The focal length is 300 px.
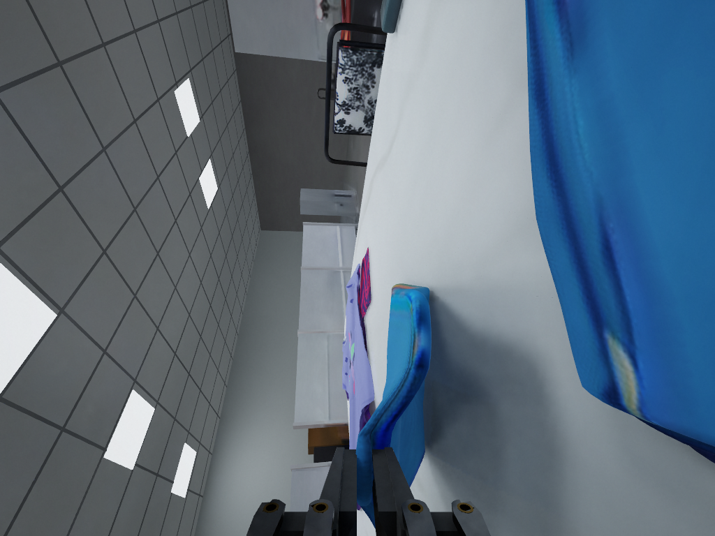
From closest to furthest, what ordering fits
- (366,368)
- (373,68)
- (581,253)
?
(581,253), (366,368), (373,68)

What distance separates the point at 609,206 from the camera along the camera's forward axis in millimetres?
100

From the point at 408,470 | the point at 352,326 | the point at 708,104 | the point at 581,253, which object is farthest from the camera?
the point at 352,326

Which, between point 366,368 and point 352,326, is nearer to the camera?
point 366,368

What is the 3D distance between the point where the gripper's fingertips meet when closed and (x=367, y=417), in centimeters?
52.8

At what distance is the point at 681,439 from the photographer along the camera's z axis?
10.0cm

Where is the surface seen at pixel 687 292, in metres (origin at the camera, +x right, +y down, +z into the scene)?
(0.089, 0.007, 0.080)

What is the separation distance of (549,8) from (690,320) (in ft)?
0.417

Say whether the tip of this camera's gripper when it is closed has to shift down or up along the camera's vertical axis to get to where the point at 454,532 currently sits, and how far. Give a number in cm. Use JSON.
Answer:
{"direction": "up", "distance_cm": 2.1}

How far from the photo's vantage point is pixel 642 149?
89mm

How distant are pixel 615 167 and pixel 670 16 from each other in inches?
1.53

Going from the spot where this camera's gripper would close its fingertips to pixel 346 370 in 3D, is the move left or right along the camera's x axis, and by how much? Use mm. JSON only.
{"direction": "left", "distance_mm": 45}

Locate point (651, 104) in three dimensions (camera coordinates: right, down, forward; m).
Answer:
(0.085, -0.047, 0.086)

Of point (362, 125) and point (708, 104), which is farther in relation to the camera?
point (362, 125)

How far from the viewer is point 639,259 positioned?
9.2 cm

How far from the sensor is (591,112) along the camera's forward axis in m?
0.103

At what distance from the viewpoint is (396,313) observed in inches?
9.69

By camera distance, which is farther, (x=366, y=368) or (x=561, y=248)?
(x=366, y=368)

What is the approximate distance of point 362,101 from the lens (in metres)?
1.304

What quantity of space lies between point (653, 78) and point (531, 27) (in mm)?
70

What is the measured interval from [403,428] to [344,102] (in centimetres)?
134.0

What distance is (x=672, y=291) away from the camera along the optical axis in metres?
0.083

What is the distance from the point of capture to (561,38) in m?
0.115

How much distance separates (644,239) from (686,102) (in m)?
0.037

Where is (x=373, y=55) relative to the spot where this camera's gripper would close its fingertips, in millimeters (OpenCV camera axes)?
(61, -960, 999)

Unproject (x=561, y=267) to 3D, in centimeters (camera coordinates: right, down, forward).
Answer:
(8.5, 0.0, 12.2)

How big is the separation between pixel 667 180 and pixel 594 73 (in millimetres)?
47
